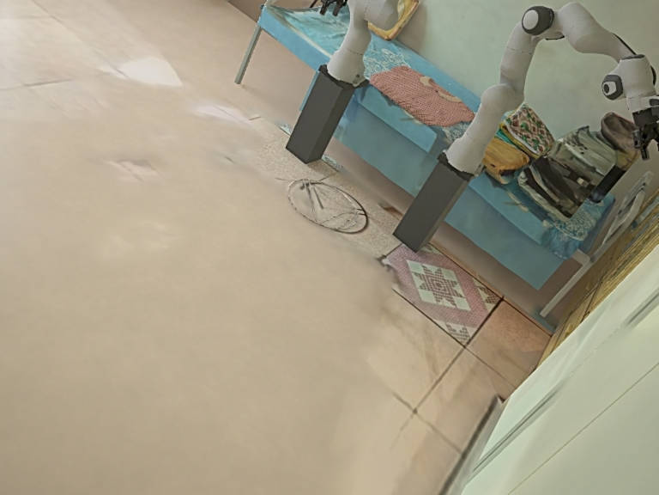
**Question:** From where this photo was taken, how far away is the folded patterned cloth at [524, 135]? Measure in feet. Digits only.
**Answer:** 10.2

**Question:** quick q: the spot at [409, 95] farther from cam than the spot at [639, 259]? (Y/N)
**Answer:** Y

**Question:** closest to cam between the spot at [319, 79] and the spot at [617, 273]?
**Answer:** spot at [617, 273]

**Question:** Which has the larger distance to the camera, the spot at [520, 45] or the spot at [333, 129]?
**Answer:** spot at [333, 129]

